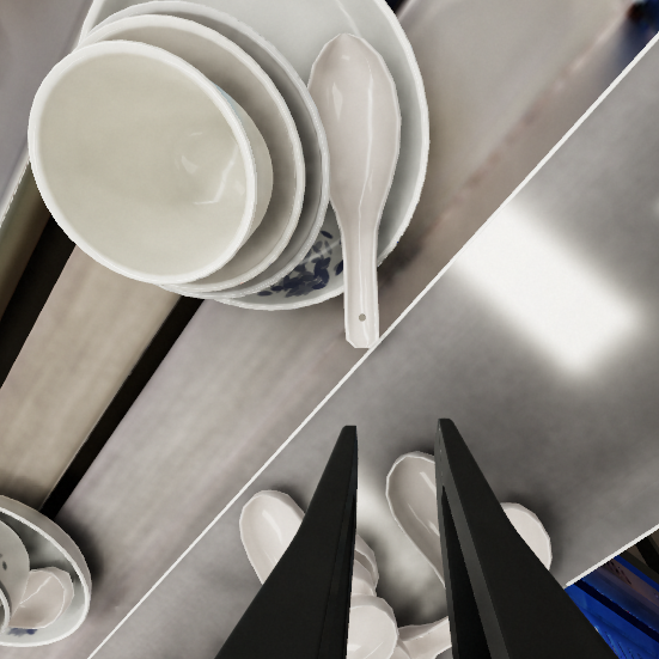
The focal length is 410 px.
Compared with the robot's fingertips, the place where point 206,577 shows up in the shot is lower.
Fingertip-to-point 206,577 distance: 0.243 m.
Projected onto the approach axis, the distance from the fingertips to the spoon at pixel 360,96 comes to 0.138 m.
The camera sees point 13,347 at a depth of 0.281 m.
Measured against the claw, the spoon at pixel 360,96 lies left.
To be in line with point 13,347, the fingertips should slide 0.255 m to the left.
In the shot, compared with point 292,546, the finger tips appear higher.
